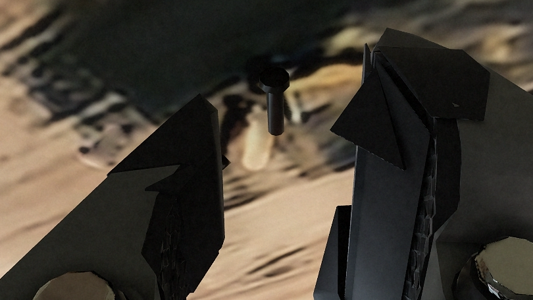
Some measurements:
Determine the axial distance between the fingertips and the black metal fastener at x=278, y=83. Tell me briefly.
Answer: Looks like 0.9 centimeters.
Determine the axial distance between the fingertips and the spot at x=248, y=268. Tell me briefly.
Answer: Looks like 2.7 centimeters.
what's the side-to-side gap from the fingers to the spot at x=248, y=268
Answer in a sentence.
Answer: It comes to 1.1 centimeters left.
